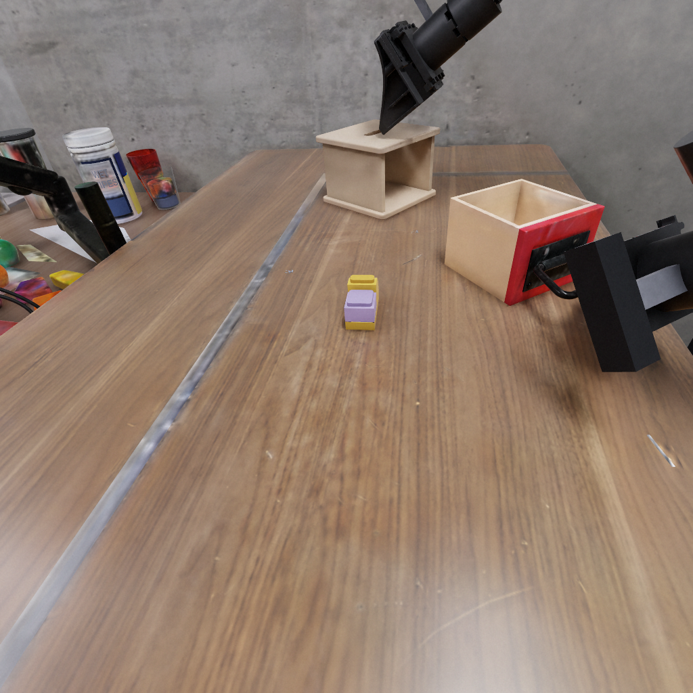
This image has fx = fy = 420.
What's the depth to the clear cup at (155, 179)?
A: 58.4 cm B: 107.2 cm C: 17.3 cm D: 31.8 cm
B
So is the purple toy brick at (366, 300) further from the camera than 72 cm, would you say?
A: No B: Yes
A
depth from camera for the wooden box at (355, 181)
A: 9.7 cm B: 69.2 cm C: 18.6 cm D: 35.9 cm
B
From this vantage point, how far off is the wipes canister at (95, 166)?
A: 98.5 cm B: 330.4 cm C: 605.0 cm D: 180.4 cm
A
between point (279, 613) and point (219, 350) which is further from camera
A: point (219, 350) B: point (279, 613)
A
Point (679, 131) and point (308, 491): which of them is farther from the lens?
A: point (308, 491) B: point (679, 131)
B
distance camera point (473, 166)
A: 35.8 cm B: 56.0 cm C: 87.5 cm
C
